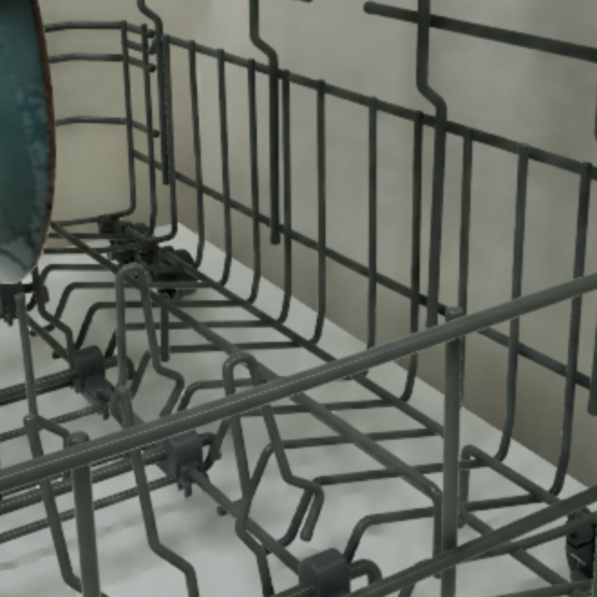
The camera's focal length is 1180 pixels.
Question: Given 100 centimetres, is pixel (234, 303) nearer the camera than that?
Answer: yes

Question: Estimate the camera's range to pixel (567, 505). (Unit: centimeters)
Answer: 35.9 centimetres

Question: Quick check: how far is pixel (467, 413) from pixel (342, 503) (centimeters)?
Answer: 10.2 centimetres

Question: Camera-wise, pixel (467, 413) or pixel (176, 293), which is closer?
Answer: pixel (467, 413)

Question: What's the distance to pixel (342, 503) from the camera position (centimeters)?
Answer: 52.9 centimetres

Question: From the camera's point of view, which is nearer: pixel (480, 583) or pixel (411, 440)?
Answer: pixel (480, 583)

